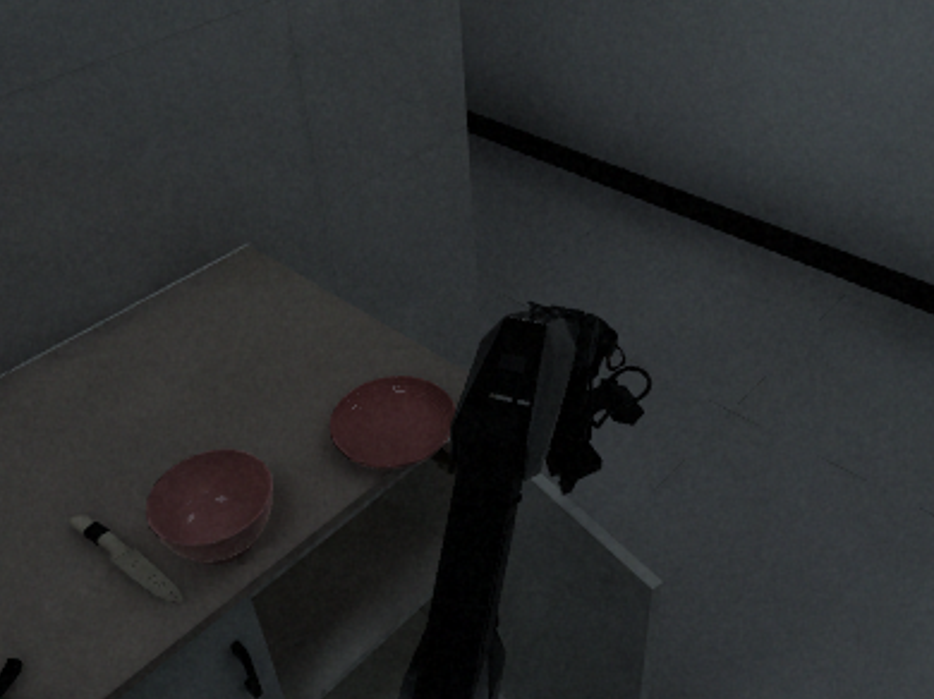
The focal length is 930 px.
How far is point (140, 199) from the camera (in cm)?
146.7
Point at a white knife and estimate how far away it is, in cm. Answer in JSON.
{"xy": [125, 561], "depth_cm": 111.6}
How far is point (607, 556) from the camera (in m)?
1.149
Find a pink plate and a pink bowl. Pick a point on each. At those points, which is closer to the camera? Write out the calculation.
Pink plate: pixel (396, 410), depth ≈ 130.5 cm
Pink bowl: pixel (209, 520), depth ≈ 116.1 cm
Depths: 116.1 < 130.5
Closer: pink bowl
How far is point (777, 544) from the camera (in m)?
2.066
